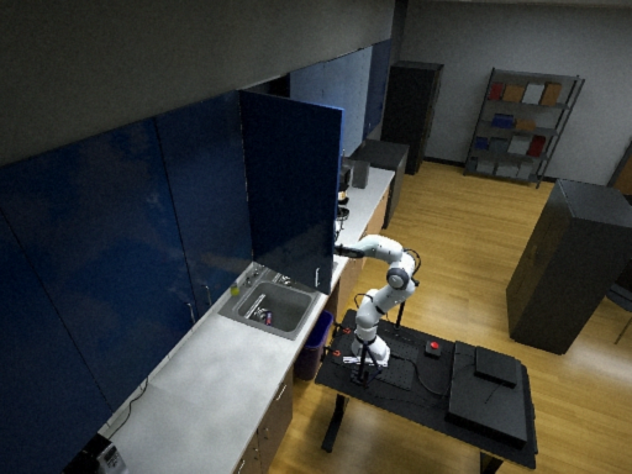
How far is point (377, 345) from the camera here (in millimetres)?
1955

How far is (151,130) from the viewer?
0.989 metres

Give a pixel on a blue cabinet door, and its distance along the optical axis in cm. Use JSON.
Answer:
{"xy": [122, 267], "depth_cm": 101.2}

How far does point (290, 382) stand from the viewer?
2.191 meters

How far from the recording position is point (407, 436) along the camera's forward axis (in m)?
2.484

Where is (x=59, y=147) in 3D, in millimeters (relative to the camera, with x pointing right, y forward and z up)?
(-575, 780, 201)

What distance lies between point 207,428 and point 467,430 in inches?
49.71

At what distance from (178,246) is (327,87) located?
1.477m

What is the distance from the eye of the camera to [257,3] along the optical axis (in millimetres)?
1338

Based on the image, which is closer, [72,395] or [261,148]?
[72,395]

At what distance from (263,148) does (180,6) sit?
0.531m

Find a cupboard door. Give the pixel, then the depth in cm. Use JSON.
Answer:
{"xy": [353, 80], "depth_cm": 265.4}

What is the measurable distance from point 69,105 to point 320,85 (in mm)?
1531

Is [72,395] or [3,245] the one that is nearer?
[3,245]

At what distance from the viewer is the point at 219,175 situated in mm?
1340

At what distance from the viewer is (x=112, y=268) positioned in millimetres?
980

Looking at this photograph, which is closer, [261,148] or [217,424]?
[261,148]

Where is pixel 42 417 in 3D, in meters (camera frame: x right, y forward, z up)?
(-0.698, 0.886, -0.461)

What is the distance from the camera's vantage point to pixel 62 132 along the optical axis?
30.82 inches
